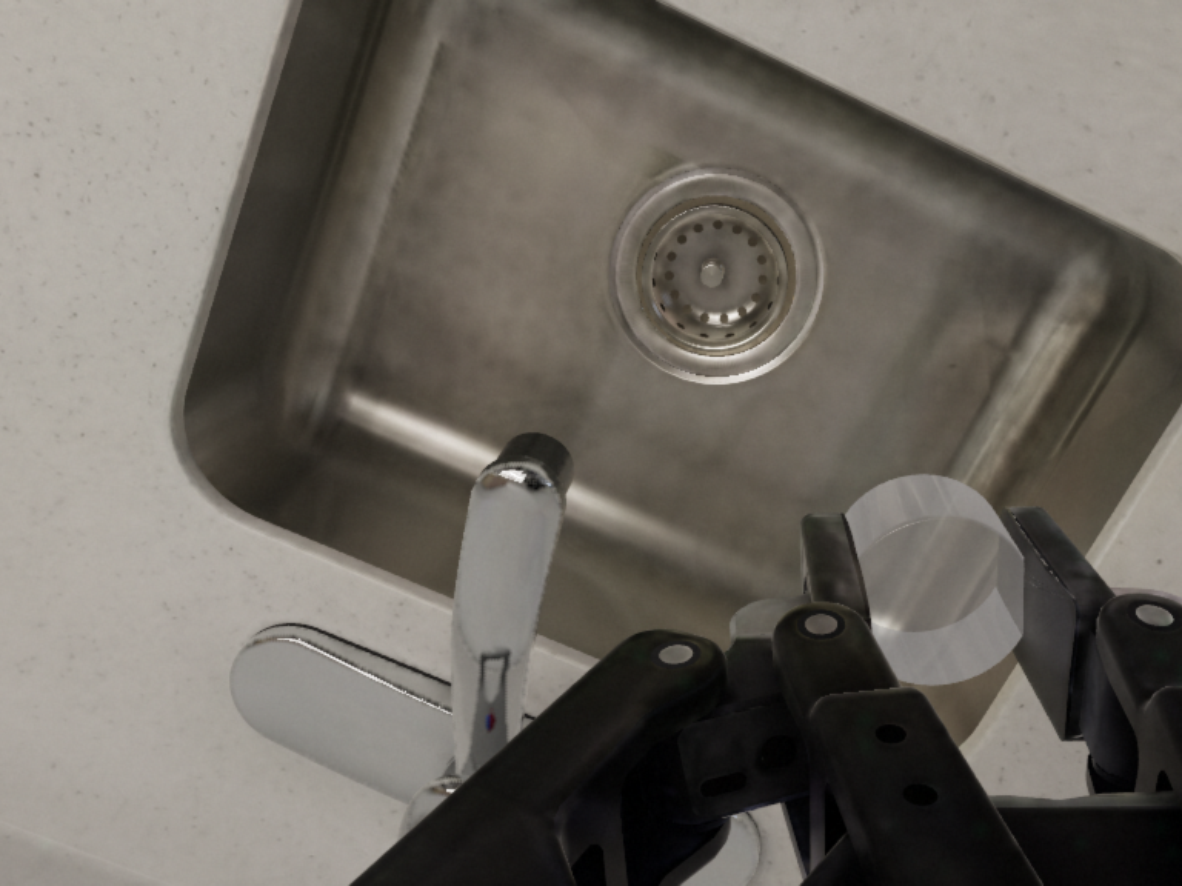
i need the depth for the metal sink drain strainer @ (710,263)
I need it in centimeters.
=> About 55.0 cm.
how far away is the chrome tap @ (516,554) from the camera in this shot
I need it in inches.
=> It's roughly 10.6 in from the lens.
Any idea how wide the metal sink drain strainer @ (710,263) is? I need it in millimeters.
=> My estimate is 79 mm.
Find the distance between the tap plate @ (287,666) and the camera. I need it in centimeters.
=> It's roughly 43.9 cm from the lens.
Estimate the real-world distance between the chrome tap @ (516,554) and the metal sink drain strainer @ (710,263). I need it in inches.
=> Close to 12.4 in.
